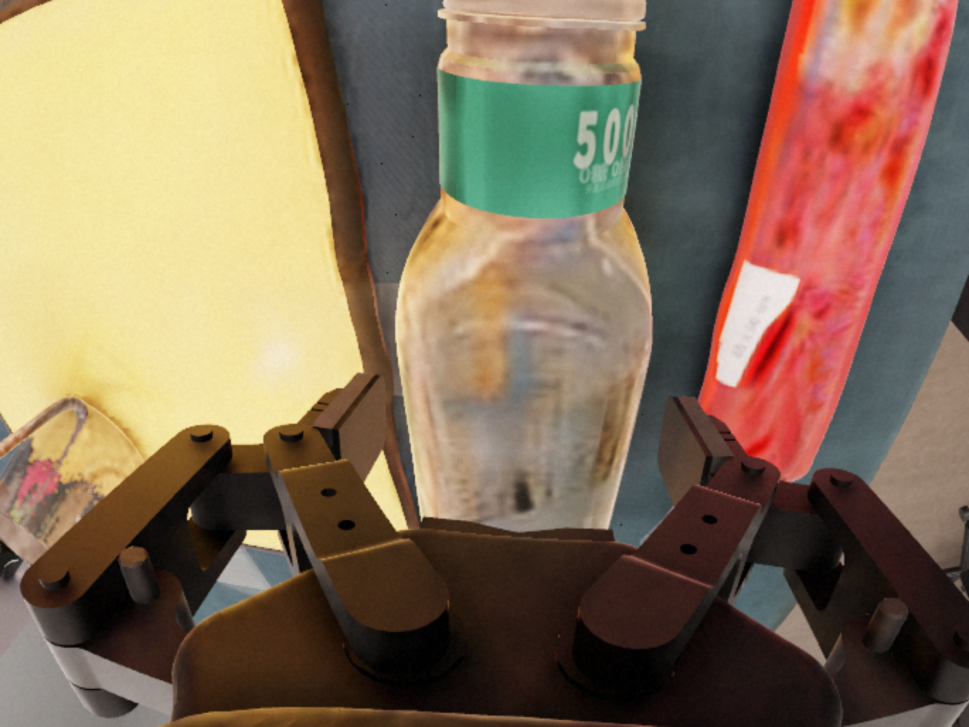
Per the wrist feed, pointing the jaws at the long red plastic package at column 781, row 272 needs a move up.
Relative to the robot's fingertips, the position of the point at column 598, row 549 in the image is lower.
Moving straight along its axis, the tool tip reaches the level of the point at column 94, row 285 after 0.03 m.
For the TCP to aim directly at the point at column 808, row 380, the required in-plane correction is 0.09 m right and 0.00 m up.
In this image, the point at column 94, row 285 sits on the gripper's left.
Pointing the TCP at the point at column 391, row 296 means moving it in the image up.
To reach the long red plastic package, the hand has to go right.
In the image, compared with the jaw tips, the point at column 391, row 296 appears higher.
